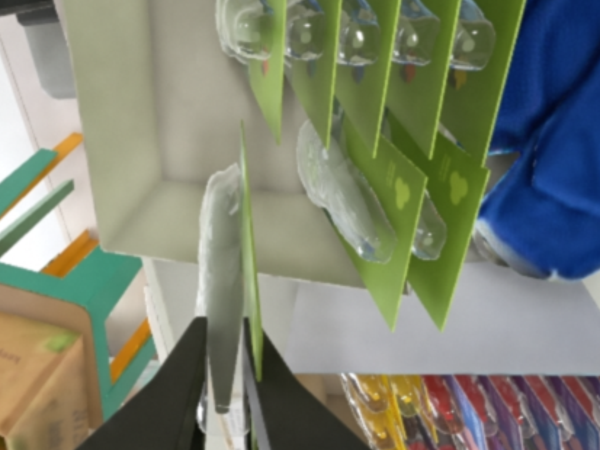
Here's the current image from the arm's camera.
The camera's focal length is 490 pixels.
> Would the green glue packet at <247, 38> be farther from the viewpoint than the surface at <552, 82>? True or false?
false
> Looking at this photo, what's the depth of the surface at <188, 157> in inches?
approx. 10.9 inches
> Compute the depth difference, the surface at <300, 289> minus the surface at <458, 250>. (in inches)
approx. 5.2 inches
